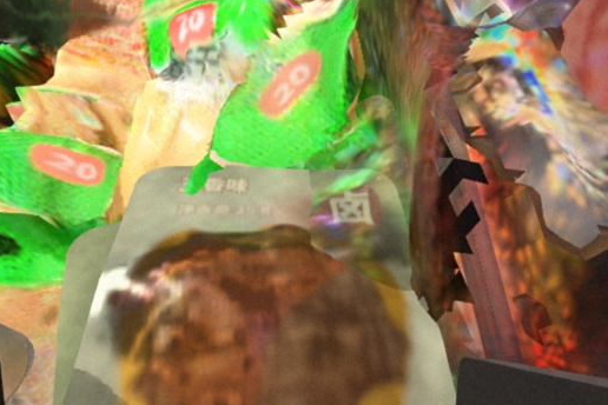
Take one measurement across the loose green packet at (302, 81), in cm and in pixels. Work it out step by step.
Physical span ≈ 3.5 cm
Edges: (247, 55), (351, 104)
Apparent span = √((351 − 247)² + (104 − 55)²) = 115 px
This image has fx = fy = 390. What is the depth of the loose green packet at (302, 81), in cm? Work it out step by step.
Distance from the camera = focal length × physical span ÷ apparent span = 390 × 3.5 ÷ 115 = 11.9 cm
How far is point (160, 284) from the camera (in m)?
0.086
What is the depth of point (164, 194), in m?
0.111
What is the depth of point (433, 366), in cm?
7.9
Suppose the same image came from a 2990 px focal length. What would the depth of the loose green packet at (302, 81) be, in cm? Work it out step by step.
Distance from the camera = focal length × physical span ÷ apparent span = 2990 × 3.5 ÷ 115 = 91.0 cm
